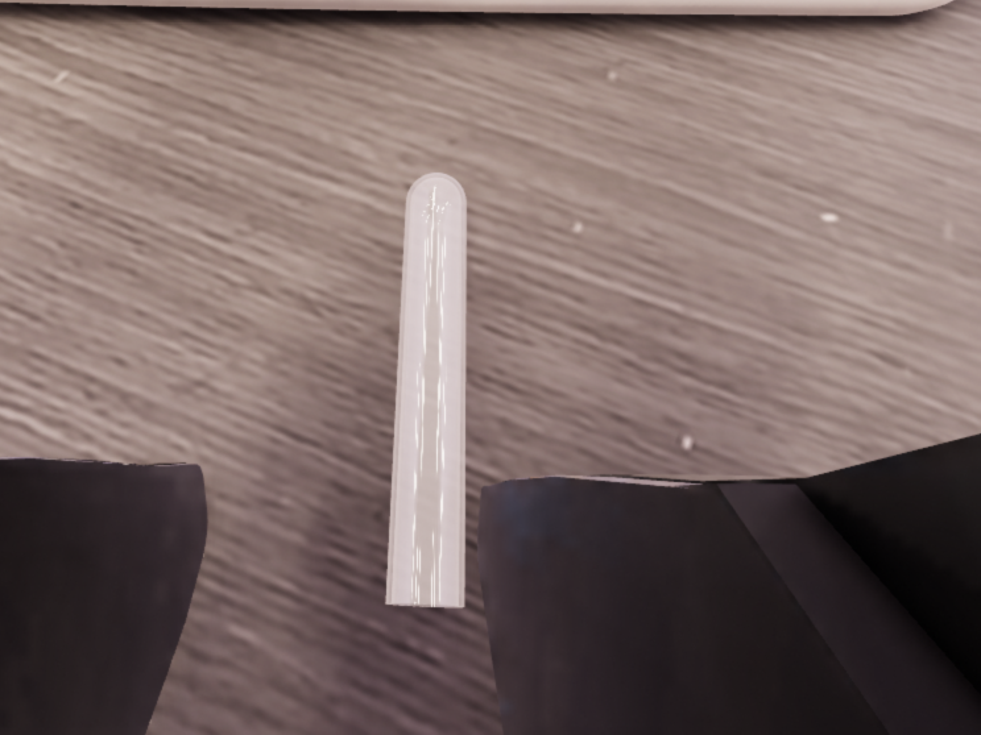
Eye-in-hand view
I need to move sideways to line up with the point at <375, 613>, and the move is 4 millimetres right.
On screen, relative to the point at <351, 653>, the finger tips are higher.
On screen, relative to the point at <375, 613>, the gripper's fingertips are higher.
